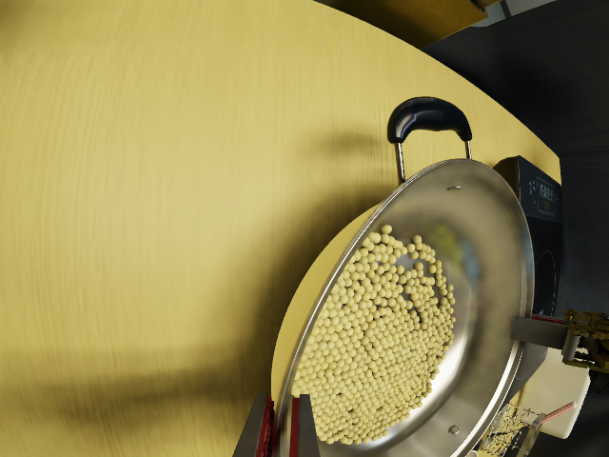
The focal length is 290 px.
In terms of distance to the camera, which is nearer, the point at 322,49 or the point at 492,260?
the point at 322,49

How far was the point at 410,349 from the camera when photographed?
0.244m

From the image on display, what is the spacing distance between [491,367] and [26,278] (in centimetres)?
39.6

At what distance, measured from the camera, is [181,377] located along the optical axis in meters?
0.154

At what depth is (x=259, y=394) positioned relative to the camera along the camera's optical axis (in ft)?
0.379

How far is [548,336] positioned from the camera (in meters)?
0.194

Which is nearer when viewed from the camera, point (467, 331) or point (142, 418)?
point (142, 418)

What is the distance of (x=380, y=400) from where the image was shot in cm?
22.2

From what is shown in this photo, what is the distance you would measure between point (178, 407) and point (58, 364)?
83 mm

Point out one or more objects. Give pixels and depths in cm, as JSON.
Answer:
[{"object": "silver wire utensil basket", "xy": [526, 446], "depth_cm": 28.4}]

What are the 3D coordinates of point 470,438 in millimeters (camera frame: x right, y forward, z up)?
(164, 201, -207)

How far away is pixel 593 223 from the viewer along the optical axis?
2.182 feet

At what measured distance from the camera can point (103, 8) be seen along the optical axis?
12.0 centimetres

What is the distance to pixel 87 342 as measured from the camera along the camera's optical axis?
12.7 cm

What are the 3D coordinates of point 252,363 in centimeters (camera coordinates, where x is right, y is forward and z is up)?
(-3.5, 17.7, -9.0)

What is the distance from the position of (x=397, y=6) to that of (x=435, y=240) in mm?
241

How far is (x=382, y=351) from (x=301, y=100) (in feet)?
0.670

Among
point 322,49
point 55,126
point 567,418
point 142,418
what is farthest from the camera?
point 567,418
